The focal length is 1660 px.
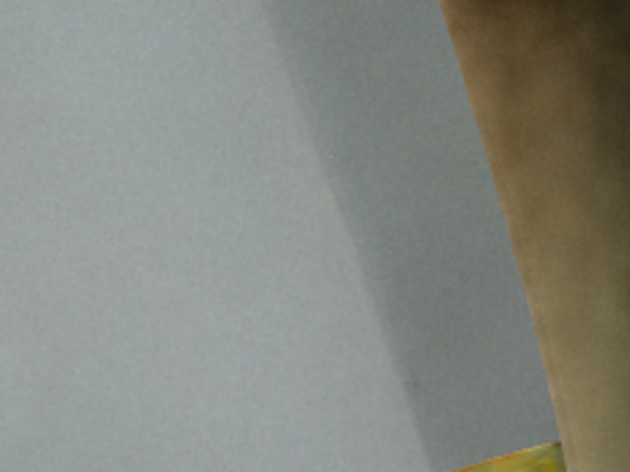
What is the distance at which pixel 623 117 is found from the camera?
0.063 metres

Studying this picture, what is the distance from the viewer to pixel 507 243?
2.424 ft

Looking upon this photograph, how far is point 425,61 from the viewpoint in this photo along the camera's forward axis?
0.733 m

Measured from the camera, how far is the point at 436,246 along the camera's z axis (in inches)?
30.18

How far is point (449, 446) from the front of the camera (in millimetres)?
806

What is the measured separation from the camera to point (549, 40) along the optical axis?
0.207 ft

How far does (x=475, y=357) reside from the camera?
0.775m

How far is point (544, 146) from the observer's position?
0.064 metres
